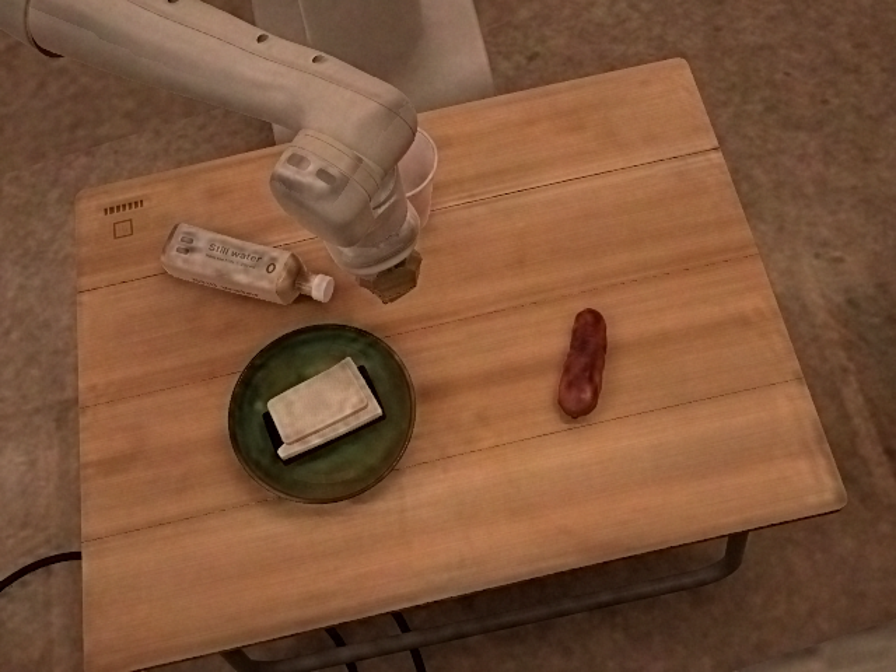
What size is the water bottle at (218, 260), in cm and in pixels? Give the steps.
Actual span ≈ 18.6 cm
Edges: (163, 246), (311, 285)
Span in the image = sqrt((311 - 163)^2 + (285 - 246)^2) = 153 px
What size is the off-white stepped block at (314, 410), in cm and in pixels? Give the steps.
Actual span ≈ 10.5 cm
Edges: (278, 429), (367, 385)
Span in the image = sqrt((367 - 278)^2 + (429 - 385)^2) = 99 px
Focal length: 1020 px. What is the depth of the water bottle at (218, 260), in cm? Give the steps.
Distance from the camera = focal length * actual span / span in the image = 1020 * 18.6 / 153 = 124.0 cm
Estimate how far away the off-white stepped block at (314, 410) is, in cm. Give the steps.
Distance from the camera = focal length * actual span / span in the image = 1020 * 10.5 / 99 = 108.2 cm
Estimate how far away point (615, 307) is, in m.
1.171
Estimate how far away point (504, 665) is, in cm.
145.2
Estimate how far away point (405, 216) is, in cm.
89.8
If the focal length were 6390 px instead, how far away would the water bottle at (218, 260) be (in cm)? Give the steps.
Distance from the camera = focal length * actual span / span in the image = 6390 * 18.6 / 153 = 776.8 cm
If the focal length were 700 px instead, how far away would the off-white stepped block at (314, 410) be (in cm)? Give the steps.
Distance from the camera = focal length * actual span / span in the image = 700 * 10.5 / 99 = 74.2 cm
